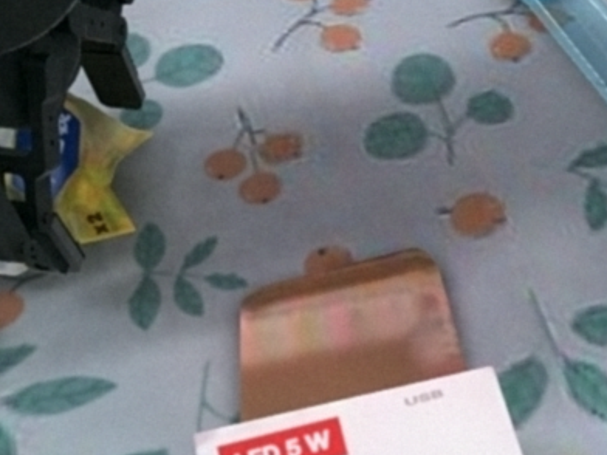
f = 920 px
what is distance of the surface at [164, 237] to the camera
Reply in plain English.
Depth: 45 cm.
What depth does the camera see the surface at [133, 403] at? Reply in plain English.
I'd estimate 40 cm.
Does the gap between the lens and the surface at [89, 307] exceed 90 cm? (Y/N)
N
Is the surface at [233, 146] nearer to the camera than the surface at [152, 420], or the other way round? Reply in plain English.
The surface at [152, 420], I think.
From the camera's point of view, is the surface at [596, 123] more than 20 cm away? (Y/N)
Y
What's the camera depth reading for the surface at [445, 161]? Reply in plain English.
It's roughly 45 cm from the lens.
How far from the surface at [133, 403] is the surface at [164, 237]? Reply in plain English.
About 9 cm, straight-line.
